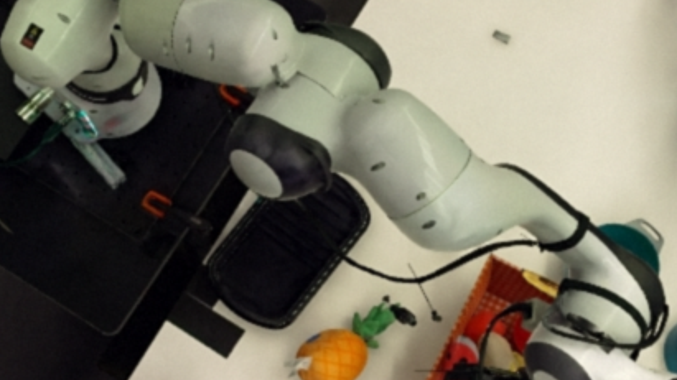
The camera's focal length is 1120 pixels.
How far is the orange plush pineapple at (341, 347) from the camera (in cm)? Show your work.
Real span ≈ 7.3 cm
Edge pixels: (331, 329), (358, 374)
Span in pixels = √((358 - 331)² + (374 - 329)²) = 52 px
Depth = focal length × real span / span in pixels = 1120 × 7.3 / 52 = 157.2 cm
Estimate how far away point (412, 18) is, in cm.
175.3
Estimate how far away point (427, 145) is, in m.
1.11
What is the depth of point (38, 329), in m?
2.45
